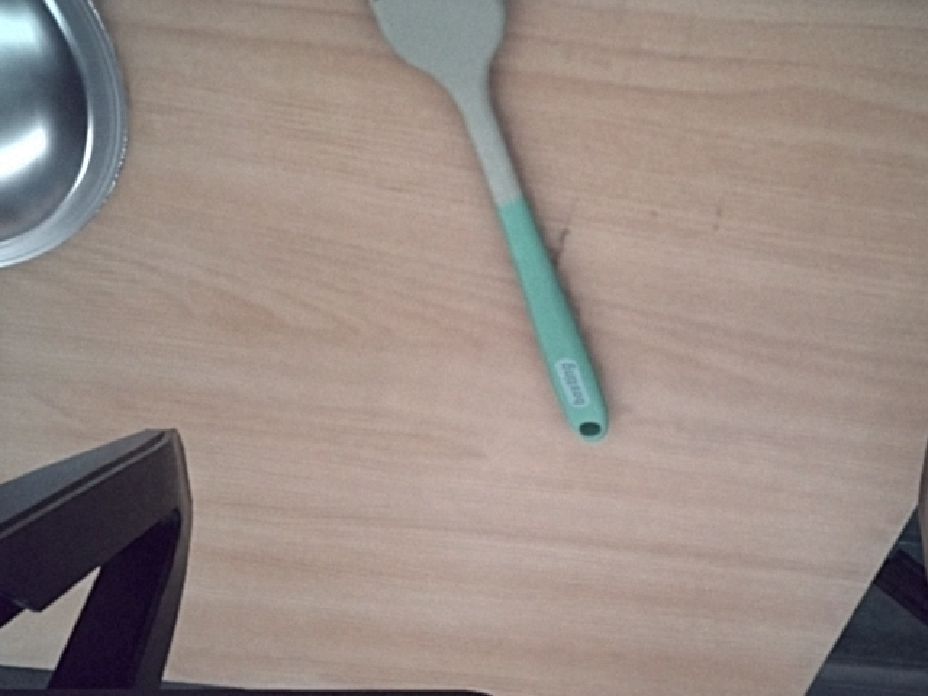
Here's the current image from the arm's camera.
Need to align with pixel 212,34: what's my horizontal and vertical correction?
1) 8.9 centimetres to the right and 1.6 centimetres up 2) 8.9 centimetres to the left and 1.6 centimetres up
2
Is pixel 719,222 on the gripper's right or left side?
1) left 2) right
2
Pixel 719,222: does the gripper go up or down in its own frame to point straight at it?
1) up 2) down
2
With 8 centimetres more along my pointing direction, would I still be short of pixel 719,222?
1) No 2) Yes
2
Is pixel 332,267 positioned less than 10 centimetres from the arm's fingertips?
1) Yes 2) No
2
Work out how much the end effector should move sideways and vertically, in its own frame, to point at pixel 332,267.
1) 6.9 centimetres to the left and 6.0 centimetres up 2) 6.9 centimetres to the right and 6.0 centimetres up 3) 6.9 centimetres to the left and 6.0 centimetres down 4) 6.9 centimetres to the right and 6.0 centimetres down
3
